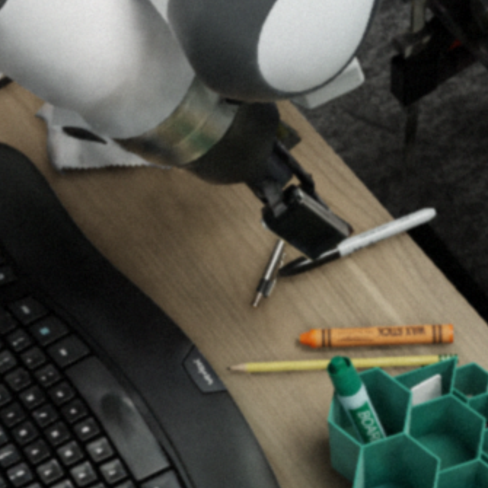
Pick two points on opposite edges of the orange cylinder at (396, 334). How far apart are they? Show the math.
True size ≈ 11.6 cm
Edges: (300, 338), (452, 333)
Size in the image = √((452 − 300)² + (338 − 333)²) = 152 px
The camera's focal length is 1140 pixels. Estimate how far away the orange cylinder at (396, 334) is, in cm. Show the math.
Depth = focal length × true size / size in the image = 1140 × 11.6 / 152 = 87.0 cm
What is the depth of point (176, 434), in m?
0.831
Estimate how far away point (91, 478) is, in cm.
80.7
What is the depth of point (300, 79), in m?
0.536
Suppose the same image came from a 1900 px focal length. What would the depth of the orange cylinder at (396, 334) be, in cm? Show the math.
Depth = focal length × true size / size in the image = 1900 × 11.6 / 152 = 145.0 cm
